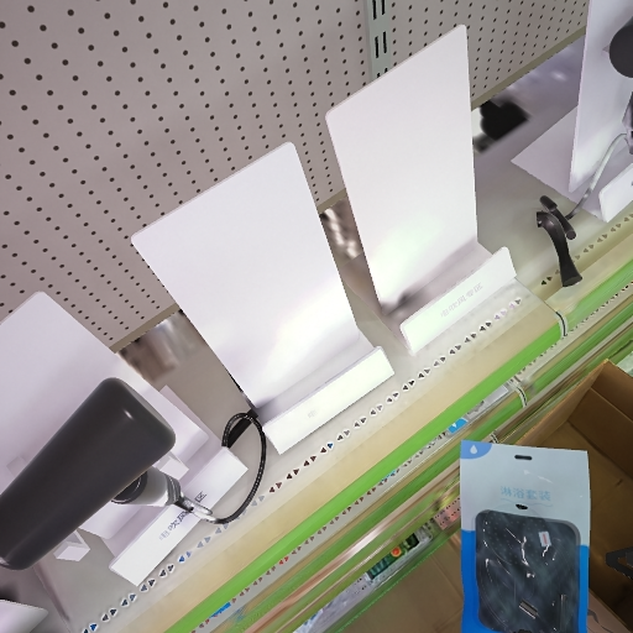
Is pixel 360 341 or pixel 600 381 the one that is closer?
pixel 360 341

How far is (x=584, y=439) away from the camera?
1551 mm

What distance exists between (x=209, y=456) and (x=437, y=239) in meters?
0.385

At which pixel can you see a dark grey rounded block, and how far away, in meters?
(97, 450), 0.416 meters

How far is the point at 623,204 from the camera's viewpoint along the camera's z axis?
733 mm

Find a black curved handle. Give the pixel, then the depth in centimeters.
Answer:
(571,276), 67.6 centimeters

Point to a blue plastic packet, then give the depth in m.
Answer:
[549, 555], 0.701 m

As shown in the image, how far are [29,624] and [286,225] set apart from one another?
0.512 m

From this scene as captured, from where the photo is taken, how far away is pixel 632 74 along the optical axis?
57.0 cm

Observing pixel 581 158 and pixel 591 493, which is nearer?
pixel 581 158

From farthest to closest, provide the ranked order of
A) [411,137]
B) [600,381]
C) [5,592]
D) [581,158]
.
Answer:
[600,381] > [581,158] > [5,592] > [411,137]

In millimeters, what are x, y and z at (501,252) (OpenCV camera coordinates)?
(232, -80, 688)

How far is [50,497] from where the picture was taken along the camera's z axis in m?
0.410

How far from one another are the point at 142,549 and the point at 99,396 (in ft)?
0.835

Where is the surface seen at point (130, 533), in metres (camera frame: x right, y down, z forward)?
(-0.216, 0.251, 0.636)

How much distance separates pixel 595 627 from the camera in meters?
1.131

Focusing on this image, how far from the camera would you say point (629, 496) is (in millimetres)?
1467

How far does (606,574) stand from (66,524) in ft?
4.712

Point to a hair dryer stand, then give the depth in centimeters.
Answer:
(386, 124), 52.2 centimeters

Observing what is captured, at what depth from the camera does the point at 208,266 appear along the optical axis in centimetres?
50.3

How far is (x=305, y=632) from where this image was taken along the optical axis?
5.549 ft
